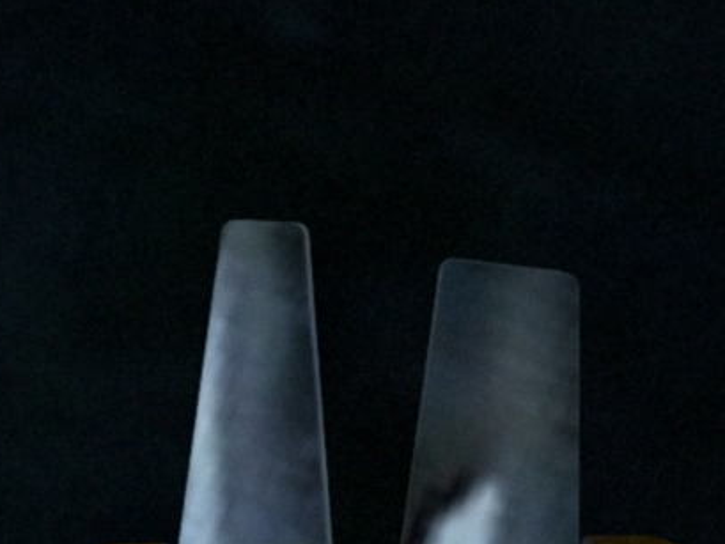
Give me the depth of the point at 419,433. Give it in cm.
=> 9.2 cm
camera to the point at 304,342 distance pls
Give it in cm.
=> 9.0 cm
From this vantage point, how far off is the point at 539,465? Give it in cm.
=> 9.0 cm
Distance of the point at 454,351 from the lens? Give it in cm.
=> 9.0 cm
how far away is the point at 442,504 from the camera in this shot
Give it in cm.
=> 9.1 cm
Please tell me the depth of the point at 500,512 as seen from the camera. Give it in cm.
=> 9.1 cm
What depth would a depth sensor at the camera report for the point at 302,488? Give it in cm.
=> 9.0 cm
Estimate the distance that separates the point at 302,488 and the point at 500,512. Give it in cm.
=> 1.4 cm
